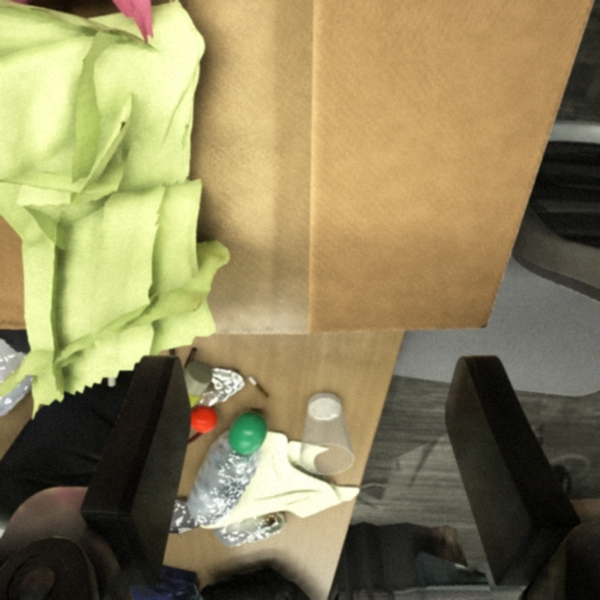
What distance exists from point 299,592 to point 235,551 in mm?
197

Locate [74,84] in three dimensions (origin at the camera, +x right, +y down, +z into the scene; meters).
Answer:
(-0.088, -0.084, 0.181)

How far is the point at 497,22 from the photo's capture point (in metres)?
0.212

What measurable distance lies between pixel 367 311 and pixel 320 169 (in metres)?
0.108

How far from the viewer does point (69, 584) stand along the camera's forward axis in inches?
2.29

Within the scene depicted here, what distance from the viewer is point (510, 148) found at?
9.81 inches

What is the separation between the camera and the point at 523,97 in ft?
0.763

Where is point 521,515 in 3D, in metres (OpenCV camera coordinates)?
(0.034, 0.033, 0.070)

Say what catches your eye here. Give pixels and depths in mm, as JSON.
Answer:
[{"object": "pink cloth", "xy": [141, 12], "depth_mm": 182}, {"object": "clear drinking cup", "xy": [336, 452], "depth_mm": 747}, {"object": "light green cloth", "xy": [134, 255], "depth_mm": 224}, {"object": "foil wrapper", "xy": [231, 384], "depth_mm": 742}]

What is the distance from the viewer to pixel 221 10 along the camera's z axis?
0.209 metres

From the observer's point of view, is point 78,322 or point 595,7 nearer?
point 78,322

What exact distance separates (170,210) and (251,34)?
9.3 cm

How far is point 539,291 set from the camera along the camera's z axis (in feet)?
2.793

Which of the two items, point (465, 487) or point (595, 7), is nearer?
point (465, 487)

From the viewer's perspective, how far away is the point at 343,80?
0.227 metres

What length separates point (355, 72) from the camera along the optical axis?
0.225m

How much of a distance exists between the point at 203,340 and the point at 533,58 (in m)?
0.571

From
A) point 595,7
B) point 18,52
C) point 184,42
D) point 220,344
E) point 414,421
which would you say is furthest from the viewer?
point 414,421
